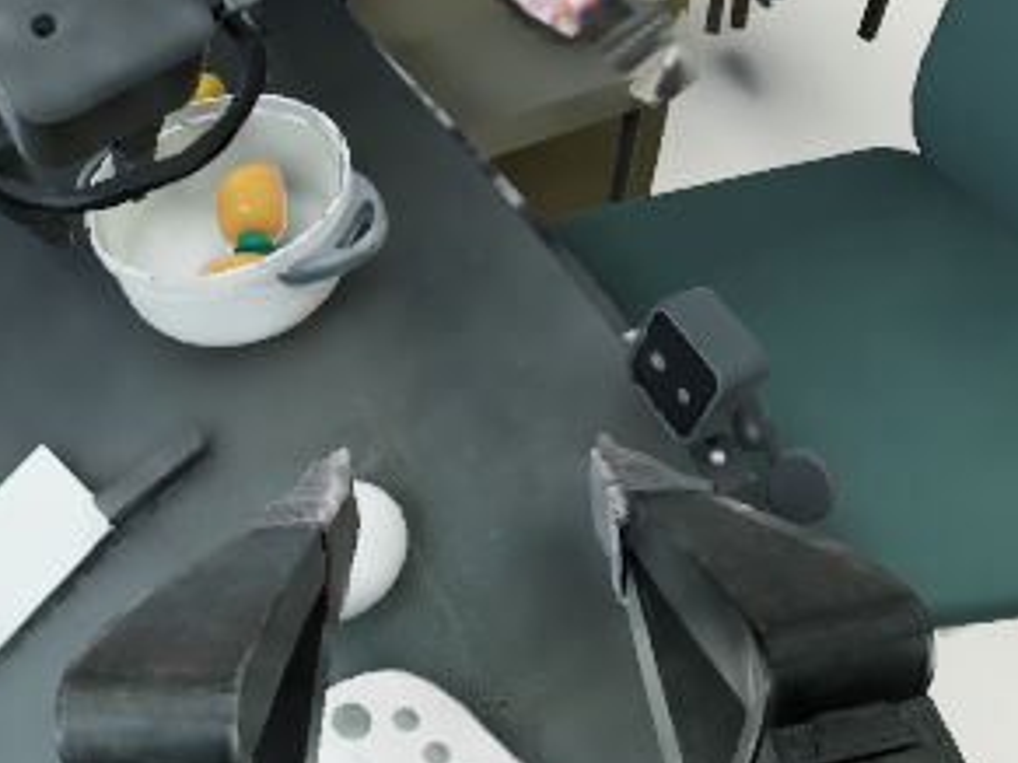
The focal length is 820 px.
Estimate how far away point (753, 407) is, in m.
0.295
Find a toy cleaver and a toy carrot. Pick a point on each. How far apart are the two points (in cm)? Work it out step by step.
Toy cleaver: pixel (36, 505), depth ≈ 29.5 cm
Toy carrot: pixel (236, 208), depth ≈ 35.1 cm
Gap in the image plane ≈ 14.4 cm
Depth gap = 35.1 − 29.5 = 5.6 cm
Distance = √(gap in the image plane² + depth gap²) = √(14.4² + 5.6²) = 15.5 cm
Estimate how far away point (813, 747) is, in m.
0.068
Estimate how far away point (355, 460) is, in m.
0.317
